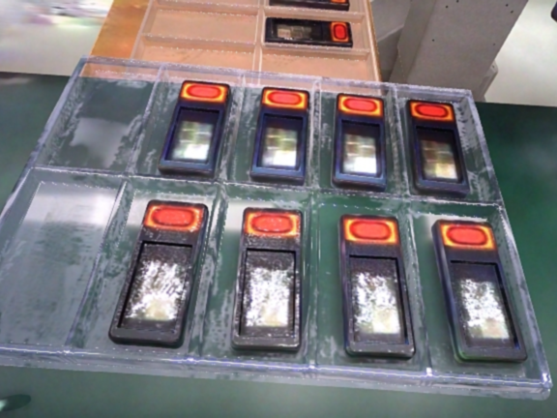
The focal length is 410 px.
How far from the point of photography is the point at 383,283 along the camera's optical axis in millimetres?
341

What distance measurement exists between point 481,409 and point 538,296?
0.118 m

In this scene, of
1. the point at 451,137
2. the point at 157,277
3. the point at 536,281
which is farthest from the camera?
the point at 451,137

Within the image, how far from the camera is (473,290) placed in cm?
34.1

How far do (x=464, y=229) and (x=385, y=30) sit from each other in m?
0.900

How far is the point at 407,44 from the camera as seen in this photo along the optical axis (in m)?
0.976

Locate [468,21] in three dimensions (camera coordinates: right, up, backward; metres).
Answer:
(0.396, 0.390, -0.839)

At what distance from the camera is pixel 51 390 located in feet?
0.987

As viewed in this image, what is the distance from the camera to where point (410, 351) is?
1.010 ft

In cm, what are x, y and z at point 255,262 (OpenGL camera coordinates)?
(-1.9, -4.5, -34.7)

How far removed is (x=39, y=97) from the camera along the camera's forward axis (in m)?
0.457

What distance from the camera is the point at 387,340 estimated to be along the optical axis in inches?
12.44

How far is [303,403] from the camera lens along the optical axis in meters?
0.302

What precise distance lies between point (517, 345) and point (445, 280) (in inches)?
2.82

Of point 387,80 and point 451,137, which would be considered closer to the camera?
point 451,137

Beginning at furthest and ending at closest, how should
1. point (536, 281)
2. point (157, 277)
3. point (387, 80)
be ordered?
point (387, 80) > point (536, 281) > point (157, 277)

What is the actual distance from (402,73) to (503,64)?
1.008m

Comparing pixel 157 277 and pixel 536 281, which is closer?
pixel 157 277

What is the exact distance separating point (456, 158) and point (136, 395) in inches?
14.32

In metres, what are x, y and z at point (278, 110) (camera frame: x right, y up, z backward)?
(0.001, 0.105, -0.439)

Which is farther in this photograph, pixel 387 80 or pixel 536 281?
pixel 387 80

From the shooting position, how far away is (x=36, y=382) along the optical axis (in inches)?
11.93

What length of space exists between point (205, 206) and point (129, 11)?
1.356 ft
